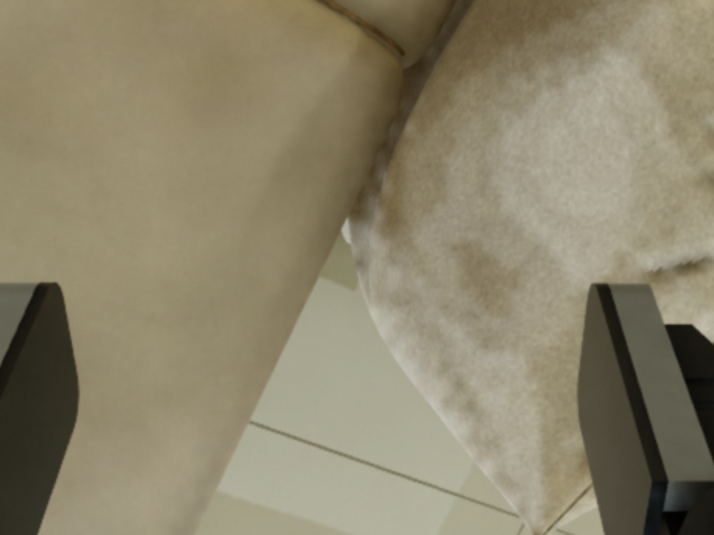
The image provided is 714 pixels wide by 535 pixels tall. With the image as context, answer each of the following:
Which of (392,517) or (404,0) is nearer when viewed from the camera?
(404,0)

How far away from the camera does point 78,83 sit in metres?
0.443

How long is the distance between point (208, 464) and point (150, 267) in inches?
3.90

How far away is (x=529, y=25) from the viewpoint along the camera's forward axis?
0.436 m

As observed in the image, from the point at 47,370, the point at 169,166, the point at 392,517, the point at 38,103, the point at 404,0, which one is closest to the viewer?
the point at 47,370

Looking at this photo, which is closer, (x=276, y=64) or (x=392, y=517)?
(x=276, y=64)

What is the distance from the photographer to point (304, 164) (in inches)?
19.47

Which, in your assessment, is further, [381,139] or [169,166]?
[381,139]

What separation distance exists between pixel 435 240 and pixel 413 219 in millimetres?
17

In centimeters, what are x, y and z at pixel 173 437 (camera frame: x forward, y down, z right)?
(50.7, 7.3, -7.9)

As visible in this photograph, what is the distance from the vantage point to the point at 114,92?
45.0 cm

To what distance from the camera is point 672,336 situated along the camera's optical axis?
13.9cm

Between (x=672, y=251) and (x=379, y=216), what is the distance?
13.4 cm

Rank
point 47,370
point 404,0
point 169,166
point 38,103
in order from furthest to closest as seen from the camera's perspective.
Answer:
point 404,0, point 169,166, point 38,103, point 47,370

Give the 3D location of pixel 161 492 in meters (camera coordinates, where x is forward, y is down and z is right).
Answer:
(0.512, 0.098, -0.085)

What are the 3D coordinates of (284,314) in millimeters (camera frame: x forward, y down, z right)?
(516, 21, -32)

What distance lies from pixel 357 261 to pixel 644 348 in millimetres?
402

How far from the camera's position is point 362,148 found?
508mm

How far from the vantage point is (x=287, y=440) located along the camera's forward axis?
95.2 cm

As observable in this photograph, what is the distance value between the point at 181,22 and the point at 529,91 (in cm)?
13.9

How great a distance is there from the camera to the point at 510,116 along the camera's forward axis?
0.431 m

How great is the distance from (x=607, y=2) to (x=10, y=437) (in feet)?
1.082

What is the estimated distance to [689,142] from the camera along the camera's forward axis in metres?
0.388
